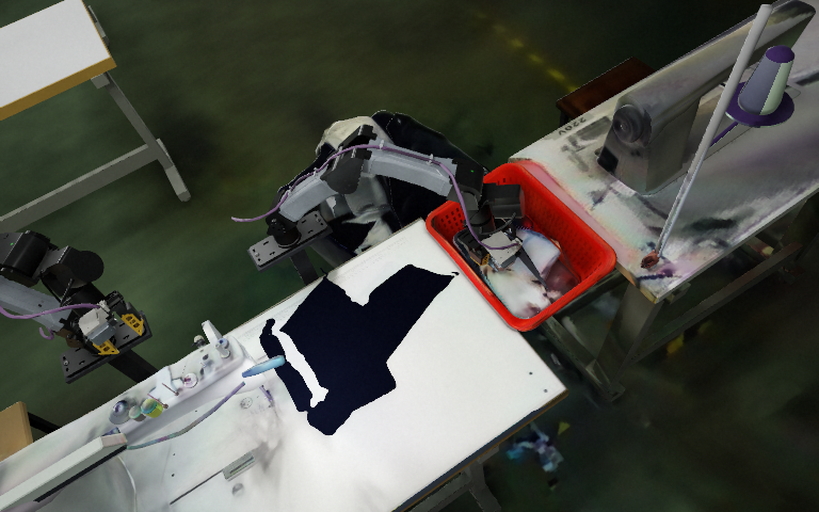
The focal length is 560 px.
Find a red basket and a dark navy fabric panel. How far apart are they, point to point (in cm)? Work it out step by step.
Red basket: at (546, 210), depth: about 140.2 cm
Dark navy fabric panel: at (340, 372), depth: about 123.5 cm
Gap across the image: about 61.4 cm
Depth gap = 140.2 - 123.5 = 16.7 cm
Distance = sqrt(gap across the image^2 + depth gap^2) = sqrt(61.4^2 + 16.7^2) = 63.6 cm
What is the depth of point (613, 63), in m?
2.807
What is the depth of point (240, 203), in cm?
263.7
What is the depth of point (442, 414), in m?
1.154
